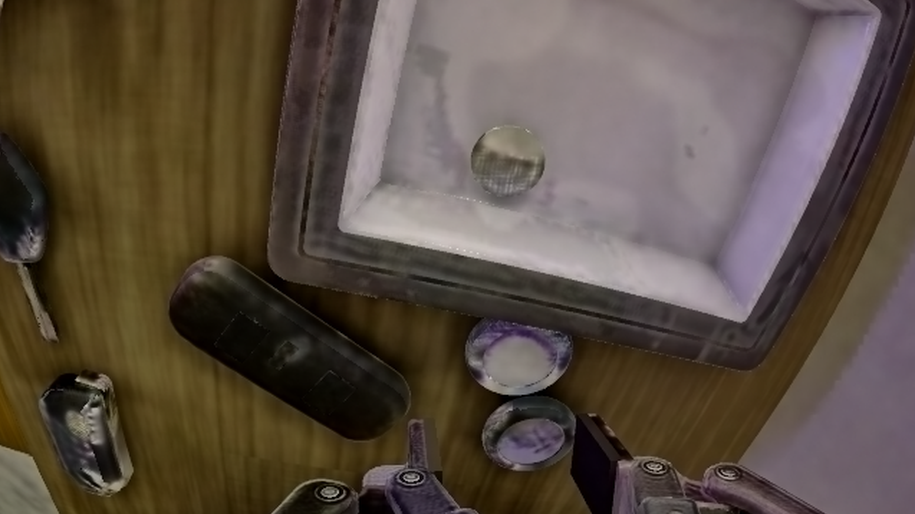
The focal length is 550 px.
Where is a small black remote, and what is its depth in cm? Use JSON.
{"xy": [242, 340], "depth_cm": 17.6}
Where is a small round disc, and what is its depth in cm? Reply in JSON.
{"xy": [516, 447], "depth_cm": 20.6}
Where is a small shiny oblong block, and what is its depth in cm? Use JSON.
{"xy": [89, 427], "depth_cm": 20.4}
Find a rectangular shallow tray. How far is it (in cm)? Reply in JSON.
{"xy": [674, 71], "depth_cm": 12.7}
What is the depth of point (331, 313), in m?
0.19
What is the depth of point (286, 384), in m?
0.19
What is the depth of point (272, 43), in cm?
13.3
